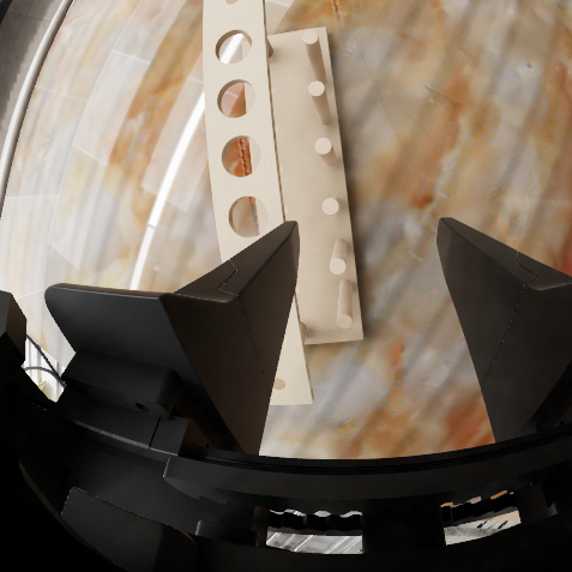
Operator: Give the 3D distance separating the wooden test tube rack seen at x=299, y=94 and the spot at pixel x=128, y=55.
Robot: About 17.2 cm
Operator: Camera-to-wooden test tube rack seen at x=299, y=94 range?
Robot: About 19.6 cm
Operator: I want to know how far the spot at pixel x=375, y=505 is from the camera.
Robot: About 3.2 cm
